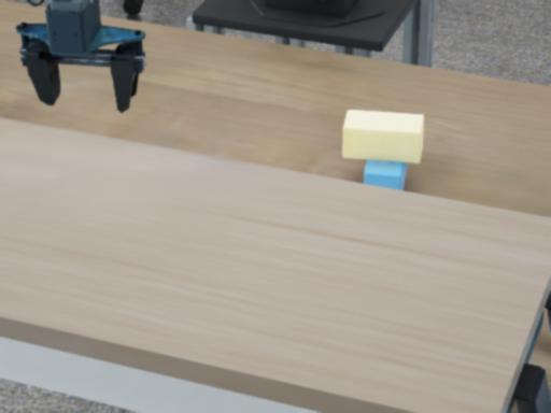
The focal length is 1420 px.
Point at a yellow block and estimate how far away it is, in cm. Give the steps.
Position in the image: (381, 142)
Endpoints: (343, 133), (422, 139)
Apparent size = sqrt((422 - 343)**2 + (139 - 133)**2) = 79 px
Actual size ~ 6.2 cm
Depth = focal length * actual size / apparent size = 1420 * 6.2 / 79 = 111.4 cm
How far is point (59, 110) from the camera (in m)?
1.266
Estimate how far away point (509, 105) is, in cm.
125.8
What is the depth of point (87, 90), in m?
1.295
